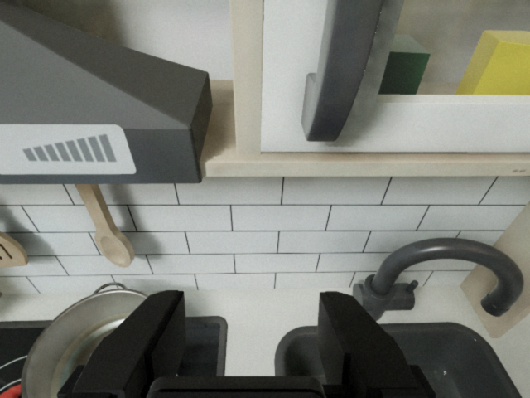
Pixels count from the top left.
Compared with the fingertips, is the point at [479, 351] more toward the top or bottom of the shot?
Bottom.

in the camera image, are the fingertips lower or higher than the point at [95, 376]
Higher.

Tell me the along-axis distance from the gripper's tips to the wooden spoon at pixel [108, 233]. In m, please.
About 0.147 meters.

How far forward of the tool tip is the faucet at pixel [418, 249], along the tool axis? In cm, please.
About 15.0 centimeters.

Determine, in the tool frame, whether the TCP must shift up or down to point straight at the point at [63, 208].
Down.

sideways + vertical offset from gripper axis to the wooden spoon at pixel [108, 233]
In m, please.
Left: 0.137 meters, then down: 0.032 meters.

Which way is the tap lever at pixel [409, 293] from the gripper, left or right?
Right.

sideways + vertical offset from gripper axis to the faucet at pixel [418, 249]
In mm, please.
Right: 148 millimeters, then down: 49 millimeters.

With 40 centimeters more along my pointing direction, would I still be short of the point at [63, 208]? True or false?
False.

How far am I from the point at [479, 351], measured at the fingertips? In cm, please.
About 35.0 centimeters.

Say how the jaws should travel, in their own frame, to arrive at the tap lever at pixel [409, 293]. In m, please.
Right: 0.169 meters, then down: 0.124 meters, then forward: 0.190 meters.

